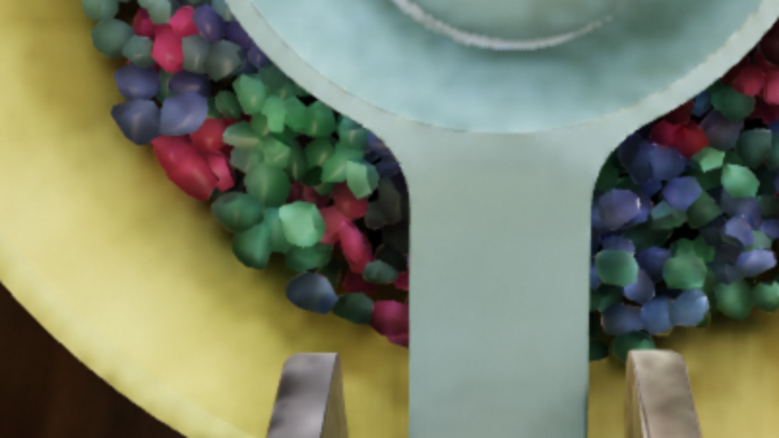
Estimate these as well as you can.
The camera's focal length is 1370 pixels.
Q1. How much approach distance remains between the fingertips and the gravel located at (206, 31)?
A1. 1.9 inches.

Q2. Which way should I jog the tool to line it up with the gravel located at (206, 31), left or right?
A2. Left.

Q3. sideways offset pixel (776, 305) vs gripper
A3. 1.6 inches to the right.

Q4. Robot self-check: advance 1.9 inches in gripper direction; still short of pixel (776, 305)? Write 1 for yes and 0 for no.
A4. 0

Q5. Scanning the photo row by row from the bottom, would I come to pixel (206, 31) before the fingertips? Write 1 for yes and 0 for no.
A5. 0.

